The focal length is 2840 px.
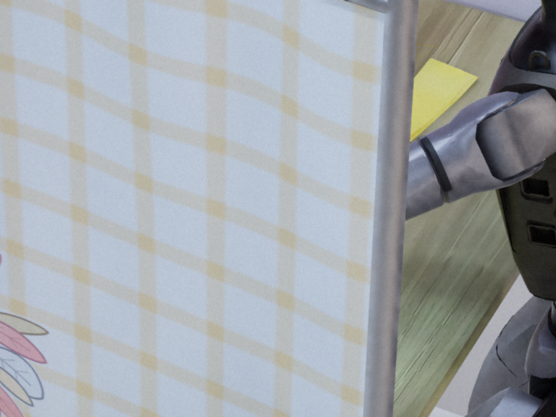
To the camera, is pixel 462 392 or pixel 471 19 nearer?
pixel 471 19

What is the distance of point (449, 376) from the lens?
283.9 cm

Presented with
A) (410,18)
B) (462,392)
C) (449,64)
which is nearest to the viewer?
(410,18)

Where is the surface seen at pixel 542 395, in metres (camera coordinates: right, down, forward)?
(0.270, 0.191, 2.903)

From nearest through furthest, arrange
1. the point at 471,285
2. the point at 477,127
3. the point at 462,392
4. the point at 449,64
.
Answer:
the point at 477,127, the point at 471,285, the point at 449,64, the point at 462,392

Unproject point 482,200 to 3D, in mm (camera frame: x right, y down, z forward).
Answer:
(218, -8, 3033)

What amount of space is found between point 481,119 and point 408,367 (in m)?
0.34

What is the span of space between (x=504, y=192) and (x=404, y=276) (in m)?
0.23

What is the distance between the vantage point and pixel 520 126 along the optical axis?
2603mm

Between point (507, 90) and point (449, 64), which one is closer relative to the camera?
point (507, 90)

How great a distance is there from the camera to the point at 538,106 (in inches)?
103.07

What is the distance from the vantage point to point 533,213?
2.73 metres

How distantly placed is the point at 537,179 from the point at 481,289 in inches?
9.41

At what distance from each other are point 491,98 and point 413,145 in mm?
87

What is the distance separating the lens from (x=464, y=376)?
3.92 meters

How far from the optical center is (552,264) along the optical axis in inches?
108.66

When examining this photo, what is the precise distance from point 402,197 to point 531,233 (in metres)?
0.80

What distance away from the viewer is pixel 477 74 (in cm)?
320.7

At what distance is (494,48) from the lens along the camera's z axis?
3.25m

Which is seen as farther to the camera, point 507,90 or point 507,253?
point 507,253

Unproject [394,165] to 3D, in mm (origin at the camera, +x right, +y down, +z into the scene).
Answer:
(80, -29, 1940)

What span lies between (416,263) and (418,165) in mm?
372

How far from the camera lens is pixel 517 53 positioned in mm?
2680
